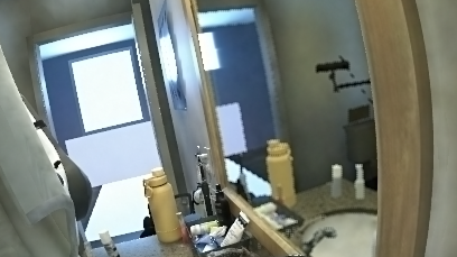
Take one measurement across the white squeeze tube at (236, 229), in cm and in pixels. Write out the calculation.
Physical size ~ 9.2 cm
Edges: (228, 244), (245, 216)
Apparent size = sqrt((245 - 228)**2 + (244 - 216)**2) = 33 px
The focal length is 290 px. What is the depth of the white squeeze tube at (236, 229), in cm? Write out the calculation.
Distance from the camera = focal length * physical size / apparent size = 290 * 9.2 / 33 = 80.8 cm
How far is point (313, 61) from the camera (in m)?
0.366
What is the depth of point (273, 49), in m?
0.464
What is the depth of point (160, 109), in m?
2.183
